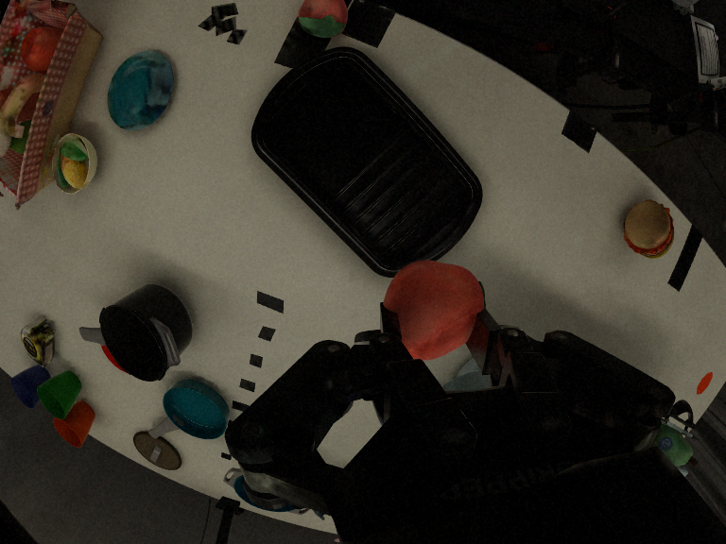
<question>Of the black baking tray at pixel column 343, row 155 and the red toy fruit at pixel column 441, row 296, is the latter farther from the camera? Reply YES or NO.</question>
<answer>NO</answer>
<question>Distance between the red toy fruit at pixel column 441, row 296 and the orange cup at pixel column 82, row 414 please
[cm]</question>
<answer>Around 72 centimeters.</answer>
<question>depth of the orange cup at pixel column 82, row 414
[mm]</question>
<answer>The orange cup at pixel column 82, row 414 sits about 473 millimeters away.</answer>
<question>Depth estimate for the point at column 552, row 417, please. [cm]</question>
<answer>Roughly 7 centimeters.</answer>
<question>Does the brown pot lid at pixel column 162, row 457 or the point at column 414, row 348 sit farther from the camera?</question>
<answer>The brown pot lid at pixel column 162, row 457 is farther.</answer>
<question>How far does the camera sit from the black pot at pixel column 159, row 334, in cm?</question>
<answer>Roughly 34 centimeters.</answer>
